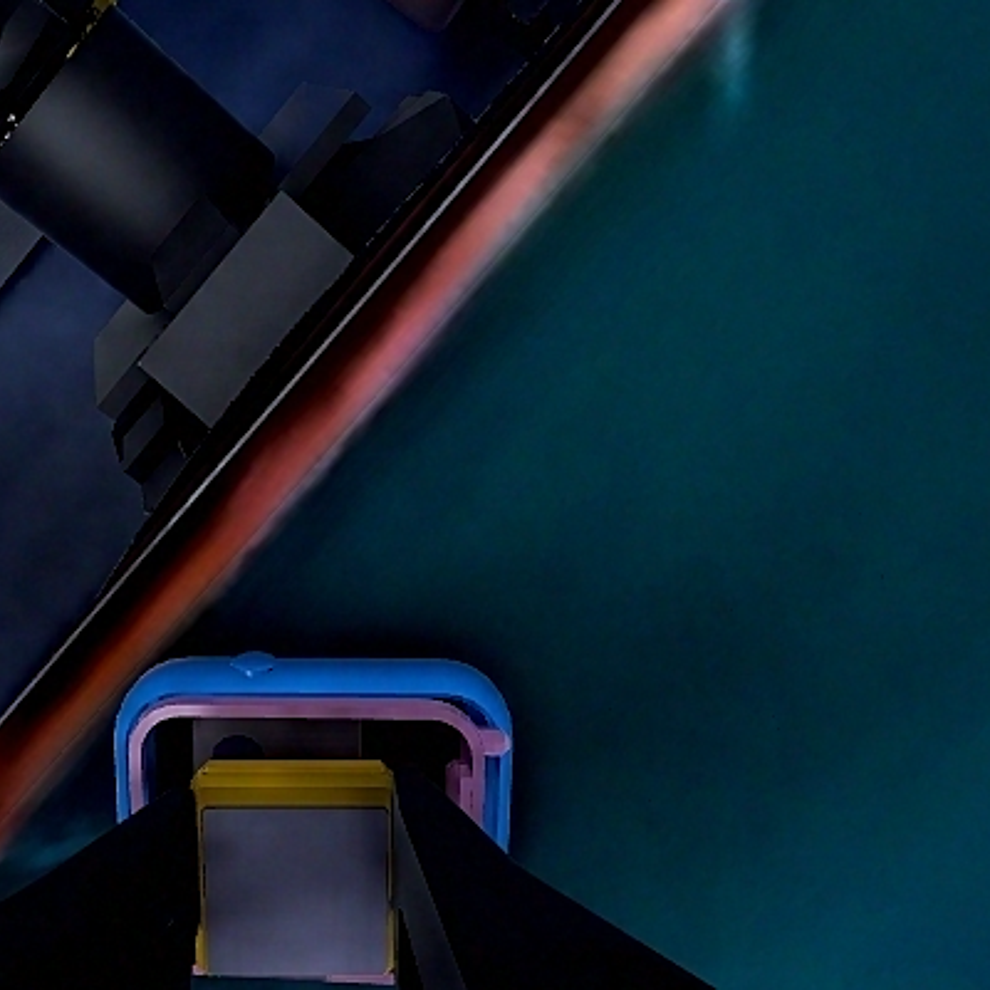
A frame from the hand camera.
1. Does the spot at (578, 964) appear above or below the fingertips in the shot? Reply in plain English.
In the shot, the spot at (578, 964) is below the fingertips.
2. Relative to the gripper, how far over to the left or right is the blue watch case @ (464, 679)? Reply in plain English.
The TCP must translate sideways to align with the blue watch case @ (464, 679), by 0.8 inches right.
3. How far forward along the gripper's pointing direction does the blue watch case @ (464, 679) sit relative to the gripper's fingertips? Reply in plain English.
The blue watch case @ (464, 679) lies ahead of the gripper tips, along the gripper axis, by 0.3 inches.
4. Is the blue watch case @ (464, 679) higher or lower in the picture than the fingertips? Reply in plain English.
In the picture, the blue watch case @ (464, 679) appears higher than the fingertips.
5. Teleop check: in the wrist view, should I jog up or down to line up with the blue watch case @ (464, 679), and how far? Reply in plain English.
In gripper coordinates, the vertical delta from the gripper's pointing axis to the blue watch case @ (464, 679) is 0.6 inches up.
